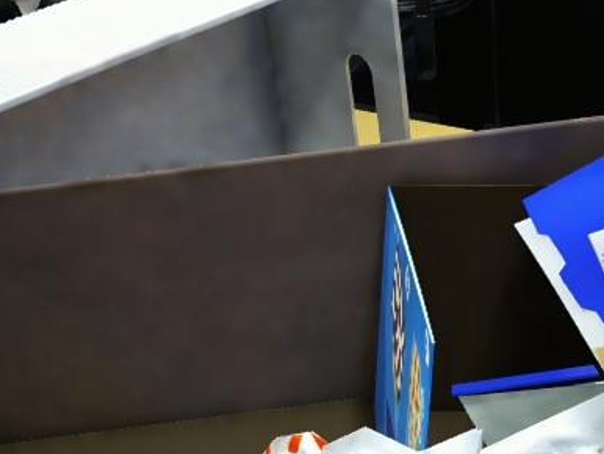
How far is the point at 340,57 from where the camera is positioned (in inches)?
38.53

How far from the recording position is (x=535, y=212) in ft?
2.07

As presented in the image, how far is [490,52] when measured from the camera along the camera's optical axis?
275.1cm

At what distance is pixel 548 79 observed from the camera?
270.9 centimetres

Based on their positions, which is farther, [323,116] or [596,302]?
[323,116]

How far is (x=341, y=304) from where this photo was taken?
73.1 centimetres

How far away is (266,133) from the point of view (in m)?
1.07

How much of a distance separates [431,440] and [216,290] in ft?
0.52

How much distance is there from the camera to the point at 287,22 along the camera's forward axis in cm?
101.2

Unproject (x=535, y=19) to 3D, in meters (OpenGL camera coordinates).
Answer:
(0.529, 0.469, -2.649)

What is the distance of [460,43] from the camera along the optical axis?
229.1 cm

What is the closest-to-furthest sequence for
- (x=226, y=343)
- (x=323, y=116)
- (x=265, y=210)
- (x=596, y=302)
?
(x=596, y=302) < (x=265, y=210) < (x=226, y=343) < (x=323, y=116)

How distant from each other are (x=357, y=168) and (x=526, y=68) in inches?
83.67

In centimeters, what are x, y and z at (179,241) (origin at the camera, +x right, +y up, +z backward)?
(-7.2, -0.9, -70.0)

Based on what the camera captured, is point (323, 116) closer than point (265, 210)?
No

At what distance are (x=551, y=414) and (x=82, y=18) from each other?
0.51 m

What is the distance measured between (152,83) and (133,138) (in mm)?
47

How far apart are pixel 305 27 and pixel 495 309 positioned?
0.38 metres

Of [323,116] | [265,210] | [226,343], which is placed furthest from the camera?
[323,116]

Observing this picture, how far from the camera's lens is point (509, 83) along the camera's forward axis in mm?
2768

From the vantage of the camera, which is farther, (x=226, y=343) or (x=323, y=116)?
(x=323, y=116)

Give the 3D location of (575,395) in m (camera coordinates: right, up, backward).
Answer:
(0.110, -0.068, -0.472)

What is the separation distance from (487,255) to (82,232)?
0.780ft
